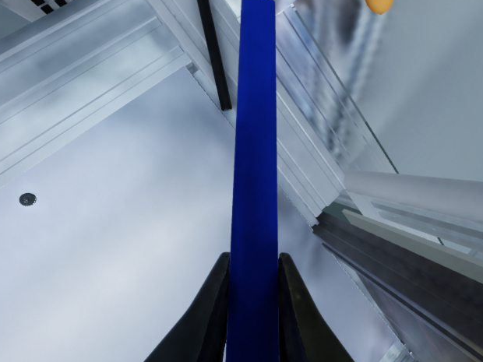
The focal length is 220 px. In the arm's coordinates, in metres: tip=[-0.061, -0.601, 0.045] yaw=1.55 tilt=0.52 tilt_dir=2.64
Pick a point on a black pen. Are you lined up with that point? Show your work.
Black pen: at (220, 88)
Where the gripper would land: (224, 204)
Gap right in the image ≈ -0.007 m
Gap up in the image ≈ 0.111 m
Image right, in the arm's axes = (cos(yaw), sin(yaw)) = (cos(1.55), sin(1.55)) = (0.021, 1.000)
Image up, in the arm's axes = (-sin(yaw), cos(yaw)) = (-1.000, 0.021)
Move = gap right * image right + gap up * image up = -0.007 * (0.021, 1.000) + 0.111 * (-1.000, 0.021) = (-0.111, -0.005) m
Target = tip + move = (-0.061, -0.601) + (-0.111, -0.005) = (-0.172, -0.606) m
Distance to move = sqrt((-0.111)^2 + (-0.005)^2) = 0.111 m
Lined up (within 0.02 m)? 0.111 >= 0.02, so no
